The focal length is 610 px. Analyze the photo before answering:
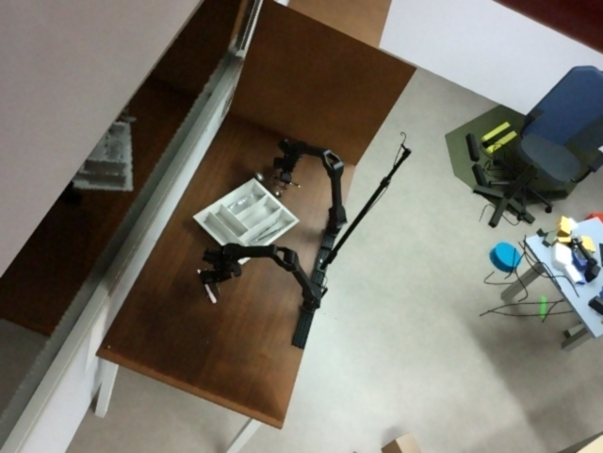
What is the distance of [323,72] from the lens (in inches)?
122.56

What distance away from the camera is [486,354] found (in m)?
4.02

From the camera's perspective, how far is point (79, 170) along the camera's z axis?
4.366 ft

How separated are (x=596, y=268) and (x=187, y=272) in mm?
2429

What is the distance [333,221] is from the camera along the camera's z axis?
3.04 m

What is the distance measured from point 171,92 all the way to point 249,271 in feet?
3.73

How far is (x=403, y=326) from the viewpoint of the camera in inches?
154.45

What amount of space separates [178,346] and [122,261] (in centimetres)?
49.8

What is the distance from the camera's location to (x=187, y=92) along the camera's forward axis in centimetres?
223.1

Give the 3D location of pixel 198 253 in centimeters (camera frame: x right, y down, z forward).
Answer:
(-48.0, 12.5, 282.8)

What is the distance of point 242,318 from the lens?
2705mm

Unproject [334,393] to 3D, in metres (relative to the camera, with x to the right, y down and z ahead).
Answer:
(0.186, 0.951, 3.475)

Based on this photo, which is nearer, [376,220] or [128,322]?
[128,322]

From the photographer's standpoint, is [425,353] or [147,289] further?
[425,353]

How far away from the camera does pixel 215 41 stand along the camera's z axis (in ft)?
7.72

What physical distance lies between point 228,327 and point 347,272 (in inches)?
59.60
